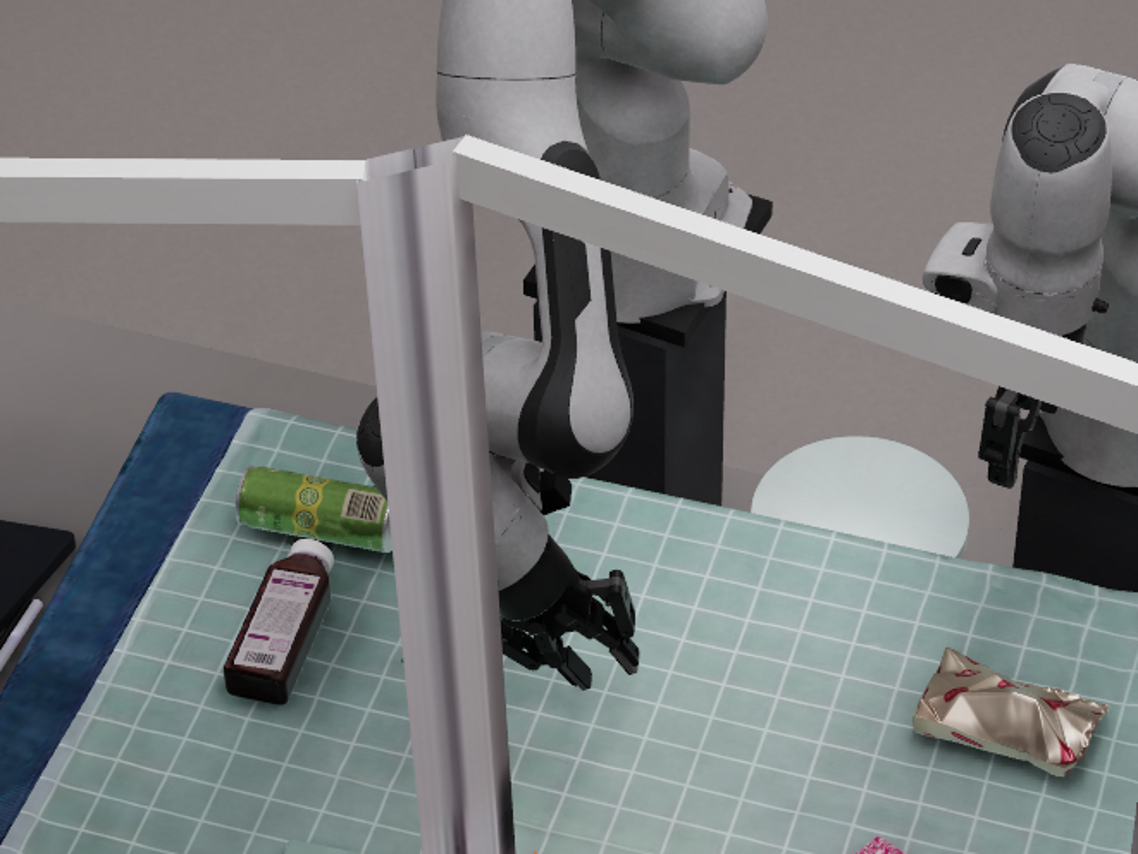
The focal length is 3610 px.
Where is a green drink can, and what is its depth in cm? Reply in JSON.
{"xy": [331, 508], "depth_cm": 321.6}
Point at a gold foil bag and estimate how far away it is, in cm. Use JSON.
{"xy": [1044, 727], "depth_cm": 302.1}
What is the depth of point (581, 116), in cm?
328.2
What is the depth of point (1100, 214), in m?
2.675
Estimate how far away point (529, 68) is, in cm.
281.2
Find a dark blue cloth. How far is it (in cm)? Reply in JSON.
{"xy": [78, 613], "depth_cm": 321.1}
